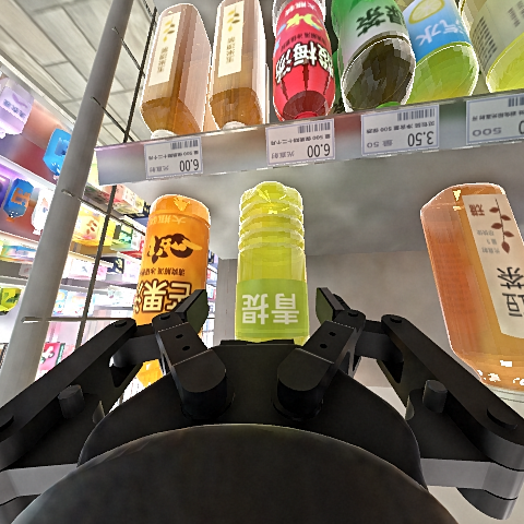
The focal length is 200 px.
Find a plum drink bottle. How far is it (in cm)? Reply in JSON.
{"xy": [301, 46], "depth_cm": 18.9}
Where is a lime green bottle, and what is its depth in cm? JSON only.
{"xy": [271, 215], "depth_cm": 17.2}
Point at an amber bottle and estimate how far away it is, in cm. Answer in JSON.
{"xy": [512, 320], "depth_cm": 15.2}
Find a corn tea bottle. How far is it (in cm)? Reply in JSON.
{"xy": [234, 79], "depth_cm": 19.9}
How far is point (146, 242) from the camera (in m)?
0.19
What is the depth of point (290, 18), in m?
0.21
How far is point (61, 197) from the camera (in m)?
0.15
